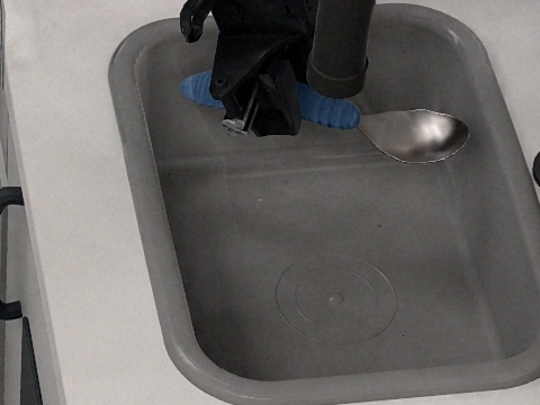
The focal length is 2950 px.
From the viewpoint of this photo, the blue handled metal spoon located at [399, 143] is 1.4 metres away.
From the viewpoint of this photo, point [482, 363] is 1.3 metres away.
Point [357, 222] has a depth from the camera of 1.4 metres.
